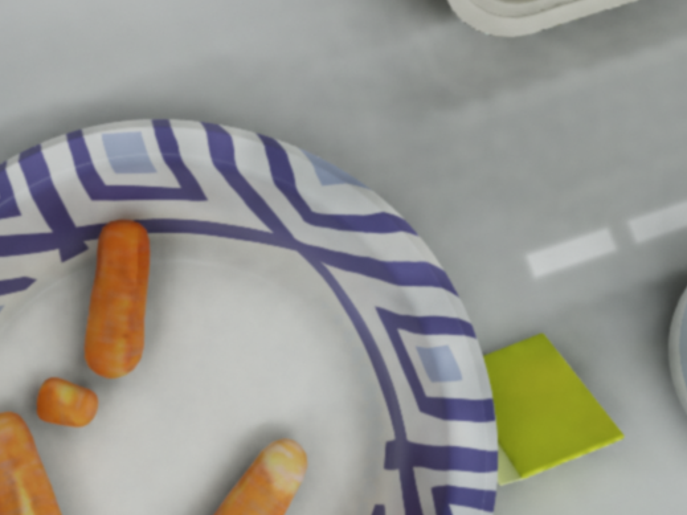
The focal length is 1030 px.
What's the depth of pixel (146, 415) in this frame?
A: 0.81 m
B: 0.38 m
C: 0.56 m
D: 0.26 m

D

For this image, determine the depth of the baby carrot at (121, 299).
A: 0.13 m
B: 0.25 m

B

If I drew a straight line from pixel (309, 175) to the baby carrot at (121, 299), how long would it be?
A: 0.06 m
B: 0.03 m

A

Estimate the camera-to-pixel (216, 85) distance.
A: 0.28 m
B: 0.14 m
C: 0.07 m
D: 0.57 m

A

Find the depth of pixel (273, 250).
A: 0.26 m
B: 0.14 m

A

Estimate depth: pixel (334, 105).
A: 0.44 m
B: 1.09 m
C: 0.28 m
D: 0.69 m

C

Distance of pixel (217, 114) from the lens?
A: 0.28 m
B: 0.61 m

A

